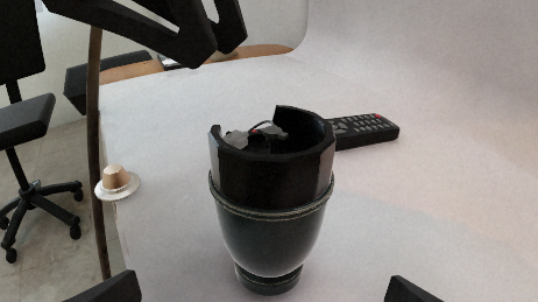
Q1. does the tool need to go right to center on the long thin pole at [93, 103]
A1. no

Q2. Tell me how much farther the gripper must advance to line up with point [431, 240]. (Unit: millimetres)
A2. 100

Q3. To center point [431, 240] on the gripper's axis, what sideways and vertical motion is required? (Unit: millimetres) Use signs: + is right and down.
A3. (128, 51)

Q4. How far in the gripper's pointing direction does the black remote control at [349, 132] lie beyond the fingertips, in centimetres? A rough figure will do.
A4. 24

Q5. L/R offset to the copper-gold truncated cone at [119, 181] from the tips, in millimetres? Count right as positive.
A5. -130

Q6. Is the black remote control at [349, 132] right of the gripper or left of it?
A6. right

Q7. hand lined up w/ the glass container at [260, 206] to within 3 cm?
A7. yes

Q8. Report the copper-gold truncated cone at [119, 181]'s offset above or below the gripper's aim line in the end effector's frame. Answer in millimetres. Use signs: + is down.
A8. 26

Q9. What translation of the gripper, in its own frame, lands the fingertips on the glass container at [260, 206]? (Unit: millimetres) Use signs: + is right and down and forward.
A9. (-2, -16, 33)

